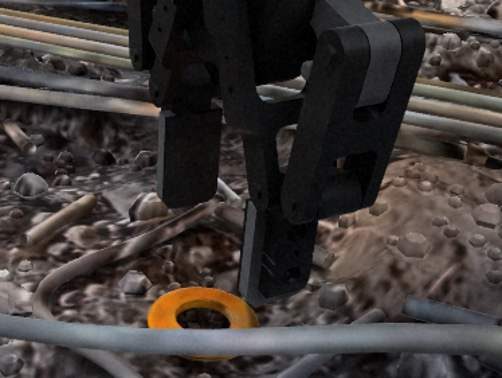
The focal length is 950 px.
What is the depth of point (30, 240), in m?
0.39
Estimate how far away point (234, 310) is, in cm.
35.2
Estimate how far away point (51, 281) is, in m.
0.36
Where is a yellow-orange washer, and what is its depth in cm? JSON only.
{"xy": [200, 296], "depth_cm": 35.8}
